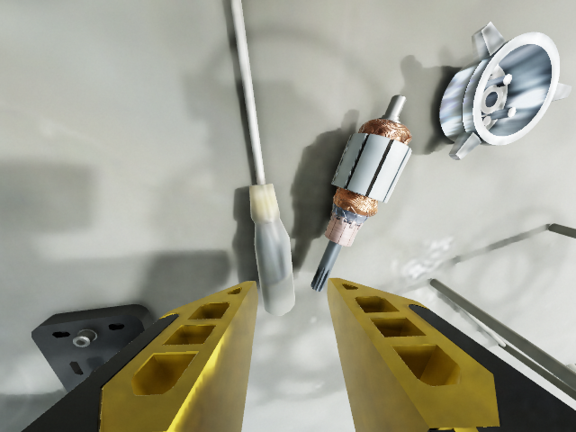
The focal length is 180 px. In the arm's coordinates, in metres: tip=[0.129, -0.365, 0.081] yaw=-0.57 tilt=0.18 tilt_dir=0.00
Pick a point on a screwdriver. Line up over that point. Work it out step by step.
Screwdriver: pixel (275, 292)
Going straight down, the gripper lands at: (283, 255)
Error right in the picture ≈ -0.008 m
Error up in the picture ≈ -0.029 m
Picture right, in the arm's axes = (cos(yaw), sin(yaw)) = (cos(-0.57), sin(-0.57)) = (0.842, -0.540)
Picture up, in the arm's axes = (-sin(yaw), cos(yaw)) = (0.540, 0.842)
Move = error right × picture right + error up × picture up = -0.008 × (0.842, -0.540) + (-0.029) × (0.540, 0.842) = (-0.022, -0.020) m
Target = tip + move = (0.129, -0.365) + (-0.022, -0.020) = (0.107, -0.385) m
Length of the move = √((-0.022)² + (-0.020)²) = 0.030 m
Lined up before the move (within 0.02 m)? 0.030 ≥ 0.02, so no
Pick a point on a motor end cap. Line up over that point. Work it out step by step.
Motor end cap: pixel (472, 116)
Going straight down, the gripper lands at: (283, 255)
Error right in the picture ≈ 0.117 m
Error up in the picture ≈ 0.081 m
Picture right, in the arm's axes = (cos(yaw), sin(yaw)) = (cos(-0.57), sin(-0.57)) = (0.842, -0.540)
Picture up, in the arm's axes = (-sin(yaw), cos(yaw)) = (0.540, 0.842)
Move = error right × picture right + error up × picture up = 0.117 × (0.842, -0.540) + 0.081 × (0.540, 0.842) = (0.142, 0.005) m
Target = tip + move = (0.129, -0.365) + (0.142, 0.005) = (0.271, -0.360) m
Length of the move = √(0.142² + 0.005²) = 0.142 m
Lined up before the move (within 0.02 m)? 0.142 ≥ 0.02, so no
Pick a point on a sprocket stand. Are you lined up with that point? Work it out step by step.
Sprocket stand: pixel (498, 327)
Going straight down, the gripper lands at: (283, 255)
Error right in the picture ≈ 0.152 m
Error up in the picture ≈ -0.064 m
Picture right, in the arm's axes = (cos(yaw), sin(yaw)) = (cos(-0.57), sin(-0.57)) = (0.842, -0.540)
Picture up, in the arm's axes = (-sin(yaw), cos(yaw)) = (0.540, 0.842)
Move = error right × picture right + error up × picture up = 0.152 × (0.842, -0.540) + (-0.064) × (0.540, 0.842) = (0.093, -0.136) m
Target = tip + move = (0.129, -0.365) + (0.093, -0.136) = (0.222, -0.501) m
Length of the move = √(0.093² + (-0.136)²) = 0.165 m
Lined up (within 0.02 m)? 0.165 ≥ 0.02, so no
